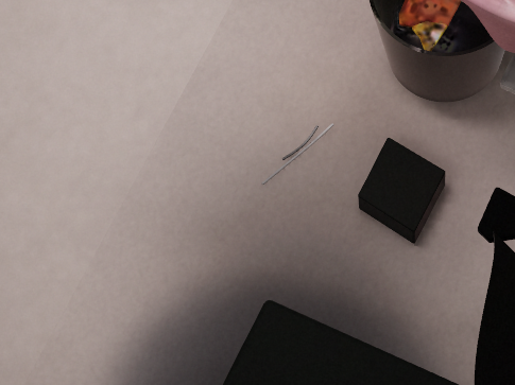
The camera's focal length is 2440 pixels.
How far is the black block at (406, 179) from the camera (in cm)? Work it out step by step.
Physical size ≈ 14.7 cm
Edge pixels: (383, 224), (419, 155)
Apparent size = √((419 − 383)² + (224 − 155)²) = 78 px
Distance from the camera = focal length × physical size / apparent size = 2440 × 14.7 / 78 = 459.8 cm
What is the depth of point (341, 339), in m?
4.052
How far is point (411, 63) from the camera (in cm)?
449.1
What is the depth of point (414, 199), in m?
4.520
